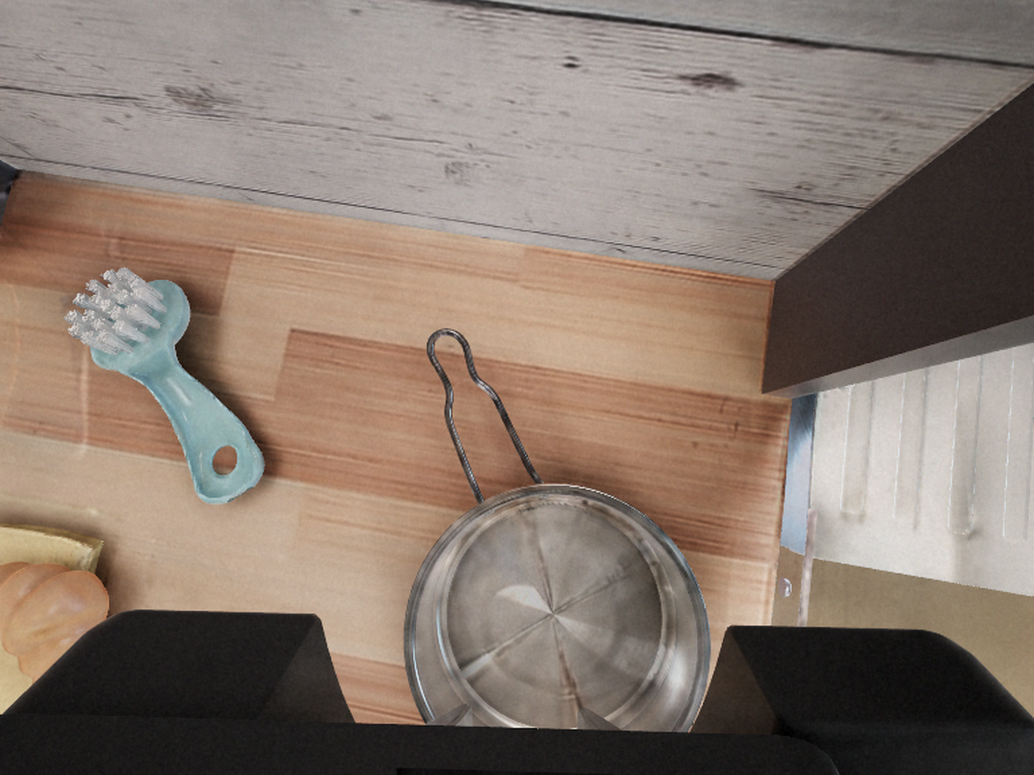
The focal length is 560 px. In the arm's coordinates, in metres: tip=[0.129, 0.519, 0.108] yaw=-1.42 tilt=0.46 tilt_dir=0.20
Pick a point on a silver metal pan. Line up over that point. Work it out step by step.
Silver metal pan: pixel (562, 624)
Going straight down, the gripper lands at: (529, 643)
Gap right in the image: about 0.011 m
Gap up in the image: about 0.007 m
Image right, in the arm's axes = (cos(yaw), sin(yaw)) = (cos(-1.42), sin(-1.42)) = (0.150, -0.989)
Image up, in the arm's axes = (-sin(yaw), cos(yaw)) = (0.989, 0.150)
Move = gap right * image right + gap up * image up = 0.011 * (0.150, -0.989) + 0.007 * (0.989, 0.150) = (0.009, -0.010) m
Goal = tip + move = (0.129, 0.519) + (0.009, -0.010) = (0.138, 0.509) m
Distance to move = sqrt(0.009^2 + (-0.010)^2) = 0.013 m
Lined up to begin with (within 0.02 m)? 0.013 < 0.02, so yes
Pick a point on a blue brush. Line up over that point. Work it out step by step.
Blue brush: pixel (132, 315)
Going straight down, the gripper lands at: (529, 643)
Gap right in the image: about -0.142 m
Gap up in the image: about 0.115 m
Image right, in the arm's axes = (cos(yaw), sin(yaw)) = (cos(-1.42), sin(-1.42)) = (0.150, -0.989)
Image up, in the arm's axes = (-sin(yaw), cos(yaw)) = (0.989, 0.150)
Move = gap right * image right + gap up * image up = -0.142 * (0.150, -0.989) + 0.115 * (0.989, 0.150) = (0.092, 0.158) m
Goal = tip + move = (0.129, 0.519) + (0.092, 0.158) = (0.221, 0.677) m
Distance to move = sqrt(0.092^2 + 0.158^2) = 0.183 m
Lined up to begin with (within 0.02 m)? 0.183 >= 0.02, so no
